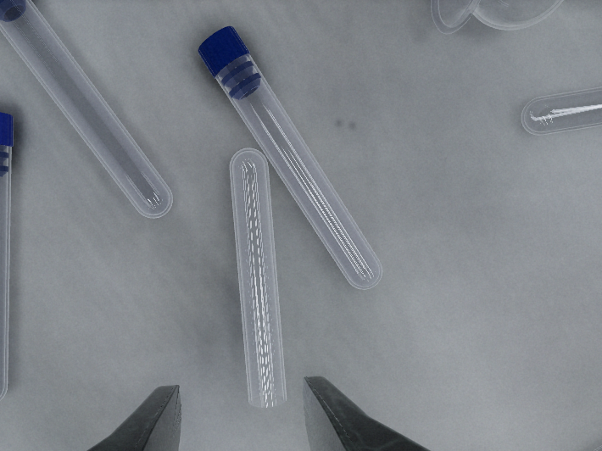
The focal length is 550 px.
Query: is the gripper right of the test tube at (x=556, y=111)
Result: No
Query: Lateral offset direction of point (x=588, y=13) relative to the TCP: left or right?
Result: From the hand's current position, point (x=588, y=13) is to the right.
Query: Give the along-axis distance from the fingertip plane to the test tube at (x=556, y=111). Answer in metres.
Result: Ignoring sideways offset, the test tube at (x=556, y=111) is ahead of the fingertips along the gripper's pointing direction by 0.06 m.
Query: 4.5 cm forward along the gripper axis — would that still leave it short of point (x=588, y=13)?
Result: Yes
